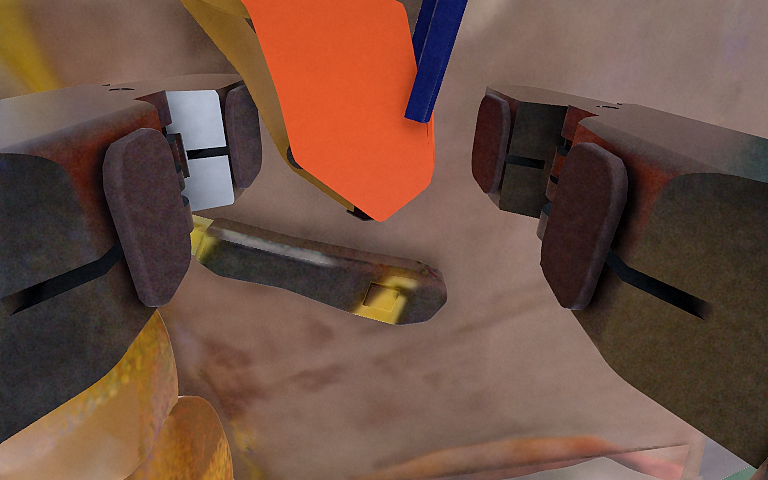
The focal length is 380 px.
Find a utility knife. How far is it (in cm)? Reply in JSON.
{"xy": [347, 272], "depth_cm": 18.9}
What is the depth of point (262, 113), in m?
0.119
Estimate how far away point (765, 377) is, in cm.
4.8
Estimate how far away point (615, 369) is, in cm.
6.4
